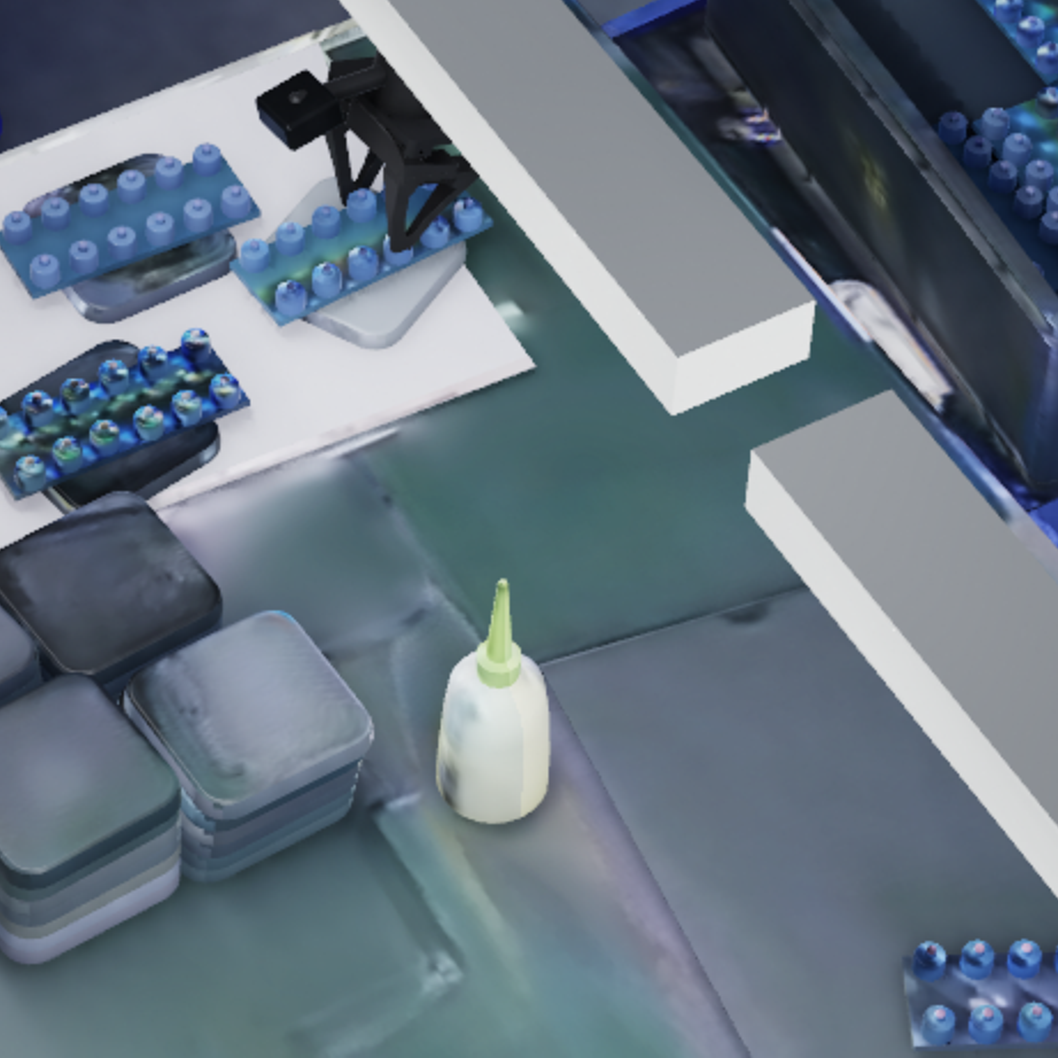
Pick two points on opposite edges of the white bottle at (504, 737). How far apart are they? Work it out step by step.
Physical span ~ 6.5 cm
Edges: (438, 737), (548, 737)
Span in pixels = 548 - 438 = 110 px
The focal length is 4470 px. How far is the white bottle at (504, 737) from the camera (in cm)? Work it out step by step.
Depth = focal length * physical span / span in pixels = 4470 * 6.5 / 110 = 264.1 cm
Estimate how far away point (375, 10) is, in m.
1.763
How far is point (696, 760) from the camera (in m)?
2.715
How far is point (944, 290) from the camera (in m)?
2.955
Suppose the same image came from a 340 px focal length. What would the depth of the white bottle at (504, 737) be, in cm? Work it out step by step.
Depth = focal length * physical span / span in pixels = 340 * 6.5 / 110 = 20.1 cm
